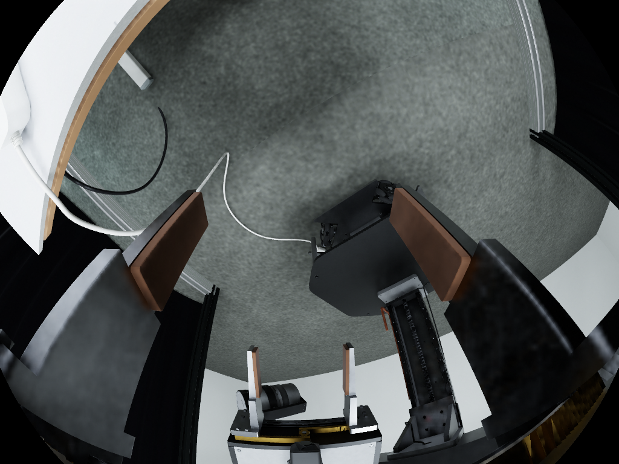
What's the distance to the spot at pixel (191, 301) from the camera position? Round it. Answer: 137 centimeters
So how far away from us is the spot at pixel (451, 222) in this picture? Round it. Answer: 6 centimeters
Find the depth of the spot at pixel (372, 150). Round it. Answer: 81 centimeters
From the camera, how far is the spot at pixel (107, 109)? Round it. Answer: 58 centimeters
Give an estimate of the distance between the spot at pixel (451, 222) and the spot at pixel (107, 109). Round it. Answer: 110 centimeters
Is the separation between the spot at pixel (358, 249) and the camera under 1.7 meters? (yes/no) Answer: yes
